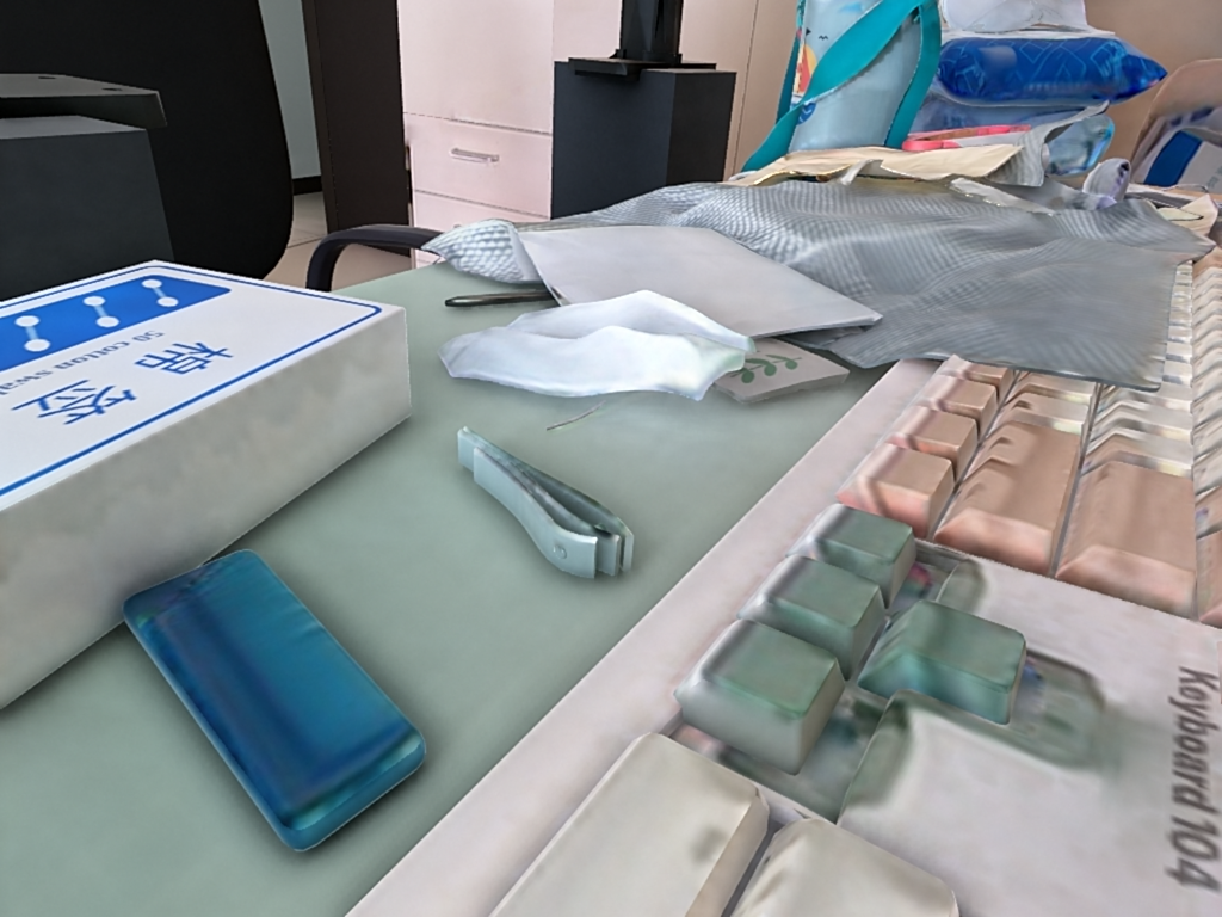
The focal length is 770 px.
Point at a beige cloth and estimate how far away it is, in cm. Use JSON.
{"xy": [982, 166], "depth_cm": 43.5}
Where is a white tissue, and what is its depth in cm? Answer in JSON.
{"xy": [693, 352], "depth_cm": 19.3}
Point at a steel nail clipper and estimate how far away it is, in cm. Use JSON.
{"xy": [554, 512], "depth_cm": 14.7}
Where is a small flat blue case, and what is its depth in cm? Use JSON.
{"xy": [301, 677], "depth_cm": 11.0}
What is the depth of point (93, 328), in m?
0.157
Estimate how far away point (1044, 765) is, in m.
0.089
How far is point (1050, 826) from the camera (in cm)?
8.1
